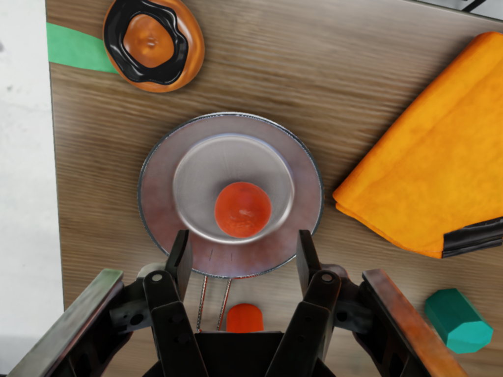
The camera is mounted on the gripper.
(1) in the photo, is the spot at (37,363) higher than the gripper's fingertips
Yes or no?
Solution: No.
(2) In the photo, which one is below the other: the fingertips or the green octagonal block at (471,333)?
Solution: The green octagonal block at (471,333) appears below the fingertips in the photo.
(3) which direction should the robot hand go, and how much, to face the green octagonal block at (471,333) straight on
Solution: 0.189 m right and 0.122 m down.
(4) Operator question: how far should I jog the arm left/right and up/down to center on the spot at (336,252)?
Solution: Jog 0.078 m right and 0.067 m down.
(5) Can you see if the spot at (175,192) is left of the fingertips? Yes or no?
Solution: Yes.
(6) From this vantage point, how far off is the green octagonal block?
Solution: Approximately 0.279 m.
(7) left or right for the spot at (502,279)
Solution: My answer: right.
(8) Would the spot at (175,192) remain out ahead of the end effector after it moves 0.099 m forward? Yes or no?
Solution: No.
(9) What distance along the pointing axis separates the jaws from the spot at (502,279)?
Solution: 0.082 m more.
